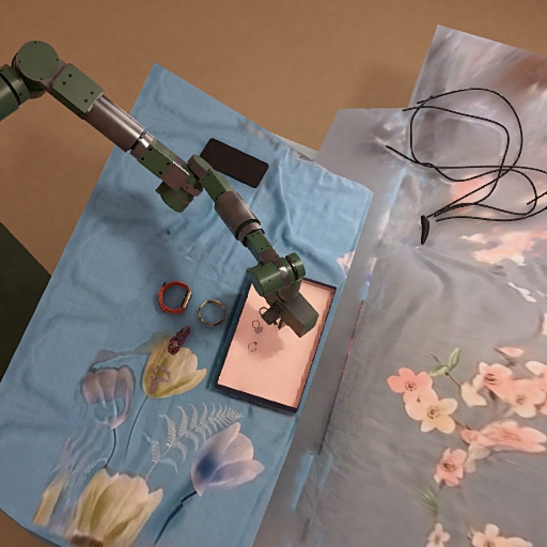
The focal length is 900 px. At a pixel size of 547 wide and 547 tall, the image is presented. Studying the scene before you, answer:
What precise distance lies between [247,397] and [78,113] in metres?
0.696

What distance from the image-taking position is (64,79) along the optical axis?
1800 mm

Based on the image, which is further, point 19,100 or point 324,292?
point 324,292

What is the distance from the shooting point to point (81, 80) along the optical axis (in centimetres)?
181.3

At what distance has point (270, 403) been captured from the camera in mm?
1926

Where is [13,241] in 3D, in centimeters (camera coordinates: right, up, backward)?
(-74.8, 9.1, -257.8)

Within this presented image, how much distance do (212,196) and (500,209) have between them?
81.5 centimetres

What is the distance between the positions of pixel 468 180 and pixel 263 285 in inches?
32.58

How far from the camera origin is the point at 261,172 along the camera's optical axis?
217.4 cm

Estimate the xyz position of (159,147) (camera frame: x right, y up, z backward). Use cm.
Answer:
(-23.7, 26.2, -186.9)

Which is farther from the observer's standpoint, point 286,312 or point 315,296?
point 315,296

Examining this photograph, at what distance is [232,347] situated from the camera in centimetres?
198.7

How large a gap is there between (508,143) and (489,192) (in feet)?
0.550

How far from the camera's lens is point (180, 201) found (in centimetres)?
189.9

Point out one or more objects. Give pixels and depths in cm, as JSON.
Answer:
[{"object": "black phone", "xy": [235, 168], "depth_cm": 217.3}, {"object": "black cable", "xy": [424, 234], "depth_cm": 220.7}, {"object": "orange smartwatch", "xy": [163, 309], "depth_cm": 198.9}]

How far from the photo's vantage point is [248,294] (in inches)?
79.94

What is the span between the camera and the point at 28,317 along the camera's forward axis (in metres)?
2.487
